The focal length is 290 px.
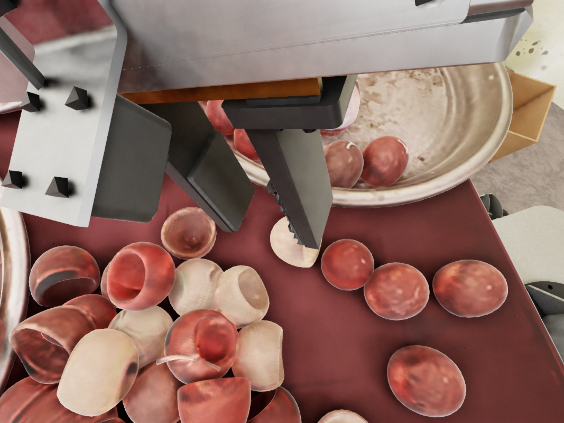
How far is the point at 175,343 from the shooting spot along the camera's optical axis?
4.77 inches

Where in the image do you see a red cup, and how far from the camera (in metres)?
(145, 279), 0.125 metres

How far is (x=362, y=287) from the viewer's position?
178 mm

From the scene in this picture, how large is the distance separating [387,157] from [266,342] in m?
0.130

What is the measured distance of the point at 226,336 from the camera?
0.141 meters

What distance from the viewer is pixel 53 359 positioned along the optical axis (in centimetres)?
13.0

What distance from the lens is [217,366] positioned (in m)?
0.124

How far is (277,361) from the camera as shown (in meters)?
0.130

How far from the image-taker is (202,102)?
22.8 centimetres

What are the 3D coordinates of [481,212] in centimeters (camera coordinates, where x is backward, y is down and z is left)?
(-20.8, 0.1, -13.6)

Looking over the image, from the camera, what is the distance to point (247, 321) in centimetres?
14.2

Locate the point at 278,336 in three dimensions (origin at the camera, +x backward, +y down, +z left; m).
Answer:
(-0.138, 0.059, 0.002)

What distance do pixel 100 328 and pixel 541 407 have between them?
228 mm

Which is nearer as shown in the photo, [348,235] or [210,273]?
[210,273]

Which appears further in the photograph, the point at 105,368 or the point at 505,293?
the point at 505,293

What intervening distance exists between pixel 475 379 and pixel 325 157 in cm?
14.8

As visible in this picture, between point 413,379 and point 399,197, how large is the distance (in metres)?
0.094

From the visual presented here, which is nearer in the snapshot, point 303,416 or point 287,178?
point 287,178
